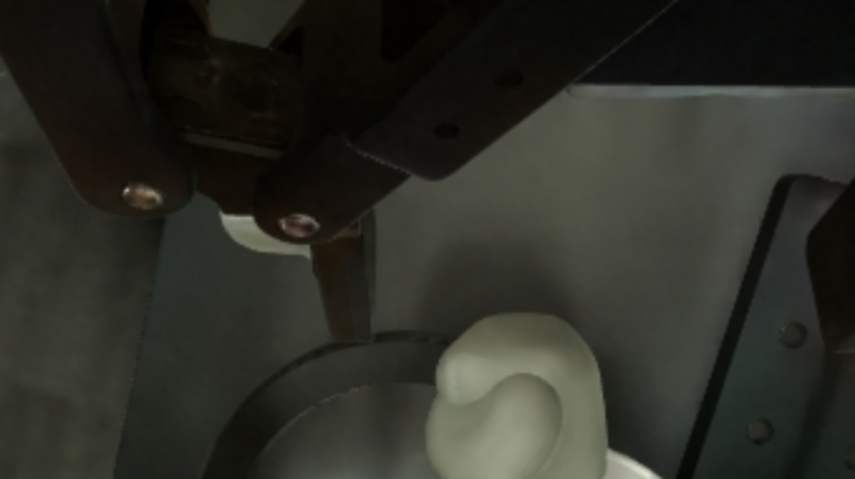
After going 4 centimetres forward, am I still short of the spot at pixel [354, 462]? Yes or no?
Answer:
yes
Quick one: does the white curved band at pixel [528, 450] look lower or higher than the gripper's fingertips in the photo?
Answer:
In the photo, the white curved band at pixel [528, 450] appears lower than the gripper's fingertips.
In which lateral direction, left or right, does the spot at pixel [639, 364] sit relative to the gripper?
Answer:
Right!
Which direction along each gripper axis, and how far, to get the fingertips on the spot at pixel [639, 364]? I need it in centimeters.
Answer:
Using the gripper's own axes, the move from the fingertips to the spot at pixel [639, 364] is 3.0 centimetres to the right, 2.2 centimetres up and 7.6 centimetres forward.
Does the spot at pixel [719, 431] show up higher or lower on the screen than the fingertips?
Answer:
In the photo, the spot at pixel [719, 431] appears lower than the fingertips.
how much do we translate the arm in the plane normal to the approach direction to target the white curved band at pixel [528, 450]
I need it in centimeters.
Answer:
Jog 0.7 centimetres to the left and 1.5 centimetres down.
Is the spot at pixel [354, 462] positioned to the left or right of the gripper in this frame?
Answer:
I'd say left.
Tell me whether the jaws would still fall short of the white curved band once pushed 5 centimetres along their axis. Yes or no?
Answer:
no
